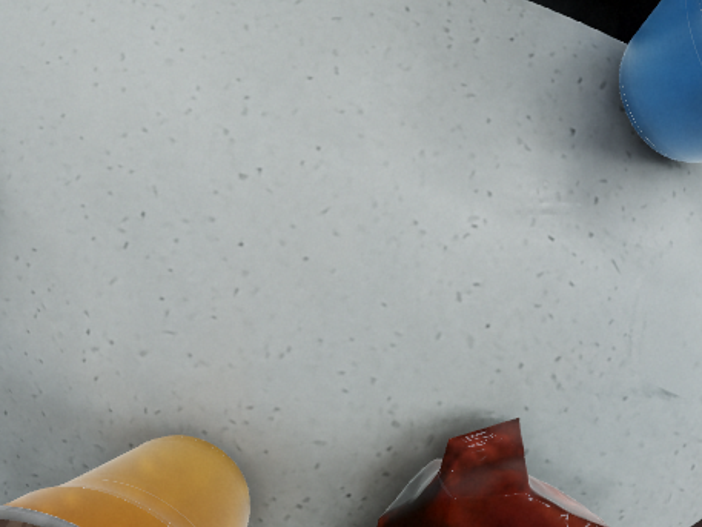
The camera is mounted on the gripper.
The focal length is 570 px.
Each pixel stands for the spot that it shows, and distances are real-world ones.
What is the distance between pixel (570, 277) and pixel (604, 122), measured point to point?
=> 6.4 cm or so.
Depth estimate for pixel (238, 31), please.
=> It's roughly 21.8 cm from the lens.
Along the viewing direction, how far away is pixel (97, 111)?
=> Around 22.0 cm.
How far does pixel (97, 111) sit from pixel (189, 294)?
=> 8.9 cm
